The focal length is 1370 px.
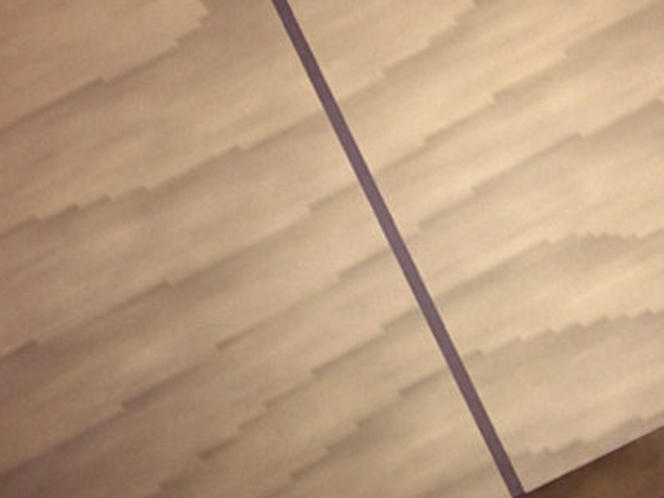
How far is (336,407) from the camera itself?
0.253ft

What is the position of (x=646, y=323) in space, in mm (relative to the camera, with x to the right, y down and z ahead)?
(18, 4, 76)

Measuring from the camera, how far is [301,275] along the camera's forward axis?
0.08m

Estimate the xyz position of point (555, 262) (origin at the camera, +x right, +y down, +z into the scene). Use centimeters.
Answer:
(1.3, 0.1, 7.7)

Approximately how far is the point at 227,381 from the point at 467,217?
0.65 inches

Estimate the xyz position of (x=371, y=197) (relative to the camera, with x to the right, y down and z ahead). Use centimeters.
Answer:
(0.2, -0.3, 7.8)

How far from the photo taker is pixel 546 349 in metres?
0.08

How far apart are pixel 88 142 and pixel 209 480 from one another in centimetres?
2.0

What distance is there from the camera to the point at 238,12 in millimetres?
79

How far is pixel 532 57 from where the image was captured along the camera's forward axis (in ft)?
0.26

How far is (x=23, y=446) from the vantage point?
7.8 centimetres

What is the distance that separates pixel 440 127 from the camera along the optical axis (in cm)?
7.8

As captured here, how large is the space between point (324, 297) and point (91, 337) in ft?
0.04

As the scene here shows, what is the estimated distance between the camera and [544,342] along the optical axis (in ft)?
0.25

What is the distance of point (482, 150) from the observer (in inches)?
3.06
